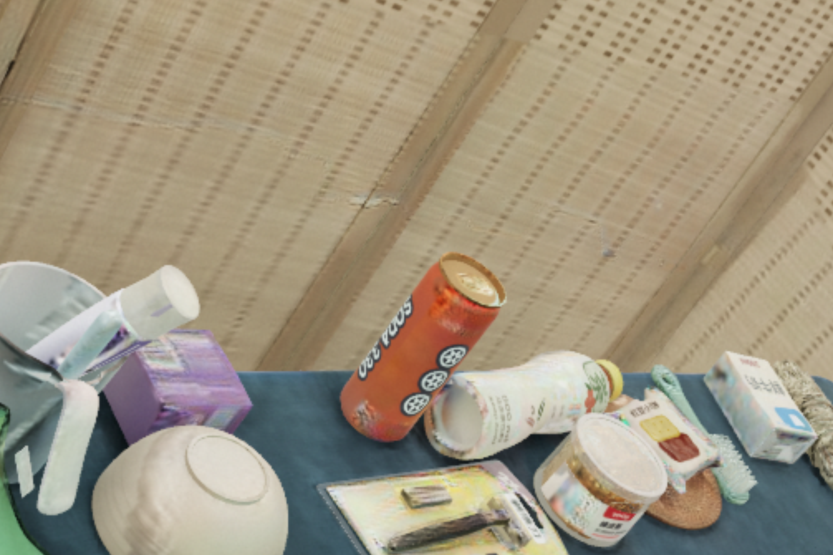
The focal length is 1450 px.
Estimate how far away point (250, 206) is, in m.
1.712
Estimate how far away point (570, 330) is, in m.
2.091
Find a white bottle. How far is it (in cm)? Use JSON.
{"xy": [504, 396], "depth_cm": 108.2}
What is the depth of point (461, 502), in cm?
105.1
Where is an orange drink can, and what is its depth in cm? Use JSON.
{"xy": [438, 315], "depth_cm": 99.1}
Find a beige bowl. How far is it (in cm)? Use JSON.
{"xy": [197, 492], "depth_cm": 82.3}
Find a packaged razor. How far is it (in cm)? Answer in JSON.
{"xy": [447, 521], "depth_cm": 99.5}
